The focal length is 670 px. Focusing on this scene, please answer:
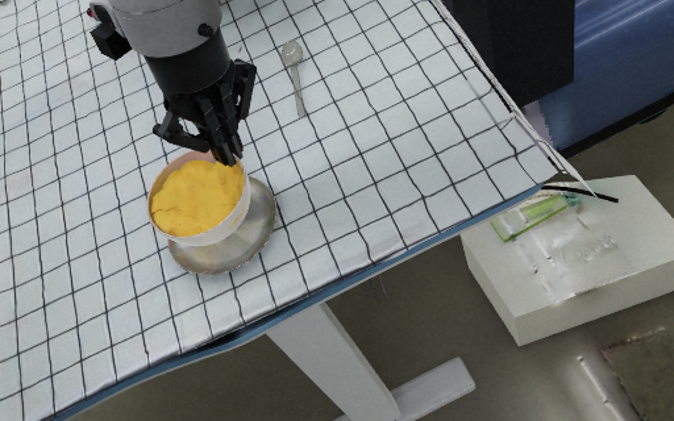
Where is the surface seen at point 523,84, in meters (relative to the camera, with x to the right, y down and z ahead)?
(0.311, -0.210, 1.127)

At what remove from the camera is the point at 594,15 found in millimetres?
1260

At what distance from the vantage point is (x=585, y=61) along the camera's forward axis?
1.208 metres

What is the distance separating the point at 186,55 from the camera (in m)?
0.597

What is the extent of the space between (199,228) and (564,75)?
72.7 cm

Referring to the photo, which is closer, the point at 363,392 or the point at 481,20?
the point at 481,20

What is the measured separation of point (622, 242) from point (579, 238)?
0.240 ft

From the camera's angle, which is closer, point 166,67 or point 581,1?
point 166,67

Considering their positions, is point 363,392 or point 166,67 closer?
point 166,67

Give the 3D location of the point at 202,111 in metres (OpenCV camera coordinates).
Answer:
(-0.132, -0.097, 0.659)

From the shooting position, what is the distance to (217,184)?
74.2cm

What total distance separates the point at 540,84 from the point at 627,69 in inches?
8.56

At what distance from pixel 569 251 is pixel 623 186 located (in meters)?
0.175

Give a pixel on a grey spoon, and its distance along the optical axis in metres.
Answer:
(288, 58), 0.904 metres

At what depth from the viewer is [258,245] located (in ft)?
2.485

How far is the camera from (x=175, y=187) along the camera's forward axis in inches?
29.50

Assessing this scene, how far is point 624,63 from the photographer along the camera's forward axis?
1.227 m

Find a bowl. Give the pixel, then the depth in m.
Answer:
(192, 241), 0.702 m

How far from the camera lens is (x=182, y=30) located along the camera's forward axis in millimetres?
572
